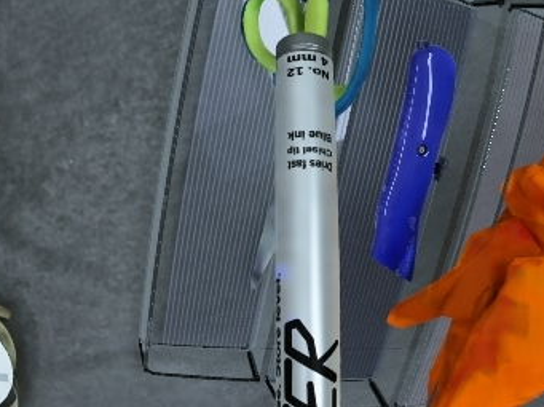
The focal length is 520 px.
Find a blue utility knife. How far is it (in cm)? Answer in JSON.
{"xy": [407, 190], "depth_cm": 28.3}
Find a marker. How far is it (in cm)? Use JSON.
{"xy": [310, 98], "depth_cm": 10.4}
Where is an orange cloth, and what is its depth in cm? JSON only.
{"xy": [519, 278], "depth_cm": 23.9}
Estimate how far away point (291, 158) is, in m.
0.102
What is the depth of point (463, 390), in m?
0.258
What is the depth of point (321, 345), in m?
0.093
